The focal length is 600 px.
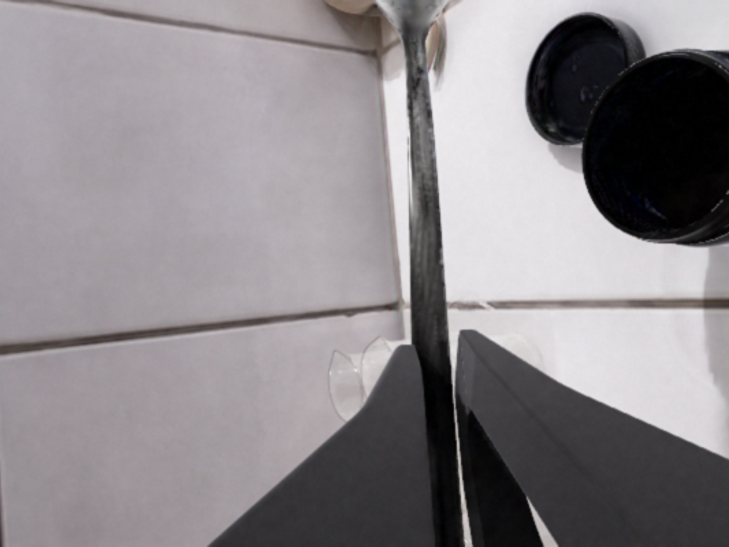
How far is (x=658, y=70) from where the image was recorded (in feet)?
0.623

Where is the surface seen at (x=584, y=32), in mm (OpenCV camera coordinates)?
(115, -126, 308)

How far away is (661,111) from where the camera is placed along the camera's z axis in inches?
8.60

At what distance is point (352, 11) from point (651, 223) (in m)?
0.302

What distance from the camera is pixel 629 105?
20.6 centimetres

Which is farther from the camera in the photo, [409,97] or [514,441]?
[409,97]

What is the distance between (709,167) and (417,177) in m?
0.147

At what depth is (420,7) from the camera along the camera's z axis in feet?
0.444

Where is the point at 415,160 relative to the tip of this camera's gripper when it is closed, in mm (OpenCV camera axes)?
(-3, -39, 9)

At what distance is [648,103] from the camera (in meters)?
0.213

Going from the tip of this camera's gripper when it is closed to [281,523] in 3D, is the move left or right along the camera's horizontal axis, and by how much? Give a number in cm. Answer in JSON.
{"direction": "left", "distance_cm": 1.9}

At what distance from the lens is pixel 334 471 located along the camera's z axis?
0.175ft

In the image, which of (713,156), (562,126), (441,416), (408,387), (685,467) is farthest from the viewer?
(562,126)

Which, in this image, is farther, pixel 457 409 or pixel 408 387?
pixel 457 409

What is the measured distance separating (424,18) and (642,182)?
13.2cm

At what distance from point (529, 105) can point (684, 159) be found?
0.415 ft

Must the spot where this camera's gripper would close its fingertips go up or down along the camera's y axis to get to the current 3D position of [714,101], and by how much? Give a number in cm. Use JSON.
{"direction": "up", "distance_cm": 7.6}

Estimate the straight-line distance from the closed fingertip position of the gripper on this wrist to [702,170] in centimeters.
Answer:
15.9

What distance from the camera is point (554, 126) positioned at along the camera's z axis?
0.329 m

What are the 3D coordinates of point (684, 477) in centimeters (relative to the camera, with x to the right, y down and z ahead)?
(2.5, 1.6, 4.5)

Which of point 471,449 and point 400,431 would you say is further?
point 471,449

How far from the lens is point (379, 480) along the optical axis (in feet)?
0.169

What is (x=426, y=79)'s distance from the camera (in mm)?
122

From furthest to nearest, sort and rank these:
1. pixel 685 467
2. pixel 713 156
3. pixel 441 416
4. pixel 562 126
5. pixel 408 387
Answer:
pixel 562 126 → pixel 713 156 → pixel 441 416 → pixel 408 387 → pixel 685 467

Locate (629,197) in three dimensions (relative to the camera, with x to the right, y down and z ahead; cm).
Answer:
(9.6, -2.7, 21.2)

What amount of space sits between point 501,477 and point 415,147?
6.3 cm
